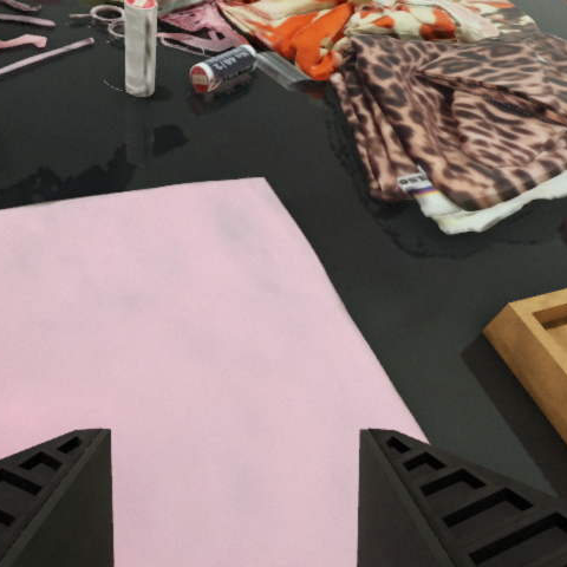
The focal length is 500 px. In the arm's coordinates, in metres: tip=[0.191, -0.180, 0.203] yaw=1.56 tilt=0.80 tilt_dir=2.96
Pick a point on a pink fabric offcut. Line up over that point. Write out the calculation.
Pink fabric offcut: at (43, 23)
Where the gripper would land: below the image
Gap right in the image ≈ -0.139 m
Gap up in the image ≈ 0.389 m
Image right, in the arm's axes = (cos(yaw), sin(yaw)) = (cos(1.56), sin(1.56)) = (0.011, 1.000)
Image up, in the arm's axes = (-sin(yaw), cos(yaw)) = (-1.000, 0.011)
Move = gap right × image right + gap up × image up = -0.139 × (0.011, 1.000) + 0.389 × (-1.000, 0.011) = (-0.391, -0.135) m
Goal = tip + move = (0.191, -0.180) + (-0.391, -0.135) = (-0.200, -0.315) m
Length of the move = √((-0.391)² + (-0.135)²) = 0.414 m
Lined up before the move (within 0.02 m)? 0.414 ≥ 0.02, so no
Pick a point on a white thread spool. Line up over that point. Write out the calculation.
White thread spool: at (138, 71)
Where the gripper would land: below the image
Gap right in the image ≈ -0.054 m
Gap up in the image ≈ 0.308 m
Image right, in the arm's axes = (cos(yaw), sin(yaw)) = (cos(1.56), sin(1.56)) = (0.011, 1.000)
Image up, in the arm's axes = (-sin(yaw), cos(yaw)) = (-1.000, 0.011)
Move = gap right × image right + gap up × image up = -0.054 × (0.011, 1.000) + 0.308 × (-1.000, 0.011) = (-0.309, -0.051) m
Goal = tip + move = (0.191, -0.180) + (-0.309, -0.051) = (-0.118, -0.231) m
Length of the move = √((-0.309)² + (-0.051)²) = 0.313 m
Lined up before the move (within 0.02 m)? 0.313 ≥ 0.02, so no
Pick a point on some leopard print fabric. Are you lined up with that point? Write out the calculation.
Leopard print fabric: at (560, 111)
Where the gripper would land: below the image
Gap right in the image ≈ 0.231 m
Gap up in the image ≈ 0.291 m
Image right, in the arm's axes = (cos(yaw), sin(yaw)) = (cos(1.56), sin(1.56)) = (0.011, 1.000)
Image up, in the arm's axes = (-sin(yaw), cos(yaw)) = (-1.000, 0.011)
Move = gap right × image right + gap up × image up = 0.231 × (0.011, 1.000) + 0.291 × (-1.000, 0.011) = (-0.288, 0.234) m
Goal = tip + move = (0.191, -0.180) + (-0.288, 0.234) = (-0.097, 0.054) m
Length of the move = √((-0.288)² + 0.234²) = 0.371 m
Lined up (within 0.02 m)? 0.371 ≥ 0.02, so no
